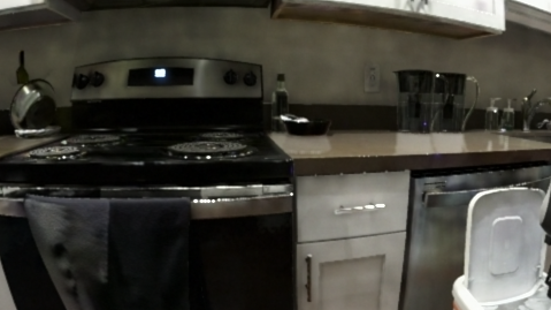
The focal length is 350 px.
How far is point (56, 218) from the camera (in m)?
0.521
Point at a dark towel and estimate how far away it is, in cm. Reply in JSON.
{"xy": [144, 272], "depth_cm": 58.8}
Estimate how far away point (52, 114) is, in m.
1.016
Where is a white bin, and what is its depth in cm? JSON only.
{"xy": [502, 262], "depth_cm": 82.7}
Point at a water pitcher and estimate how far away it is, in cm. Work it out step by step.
Pixel: (408, 80)
Edge pixels: (420, 69), (420, 133)
Size in pixels = 133 - 69 = 64 px
True size ≈ 25.7 cm
Distance from the camera = focal length · true size / size in pixels = 350 · 25.7 / 64 = 140.5 cm
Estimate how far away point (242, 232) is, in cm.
71.5
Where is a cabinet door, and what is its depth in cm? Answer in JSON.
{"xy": [359, 299], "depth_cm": 87.4}
